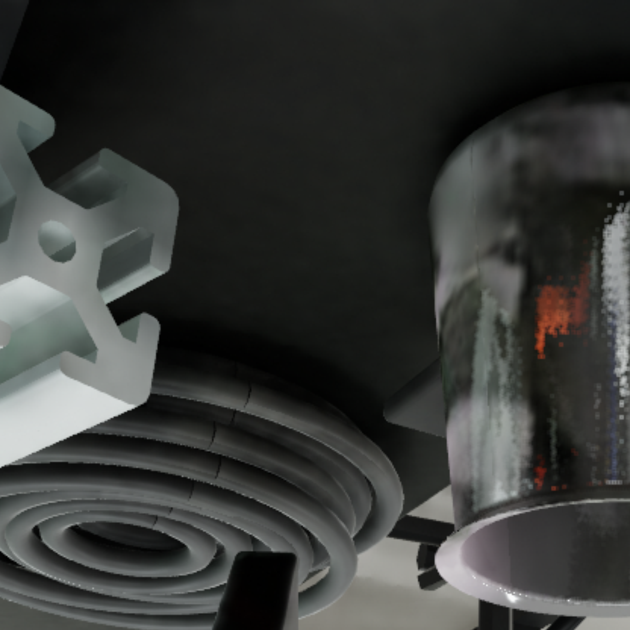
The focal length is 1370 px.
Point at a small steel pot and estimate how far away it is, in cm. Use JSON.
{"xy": [592, 229], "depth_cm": 19.7}
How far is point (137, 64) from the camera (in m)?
0.214
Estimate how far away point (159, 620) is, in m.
0.378
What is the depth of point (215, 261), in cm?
26.4
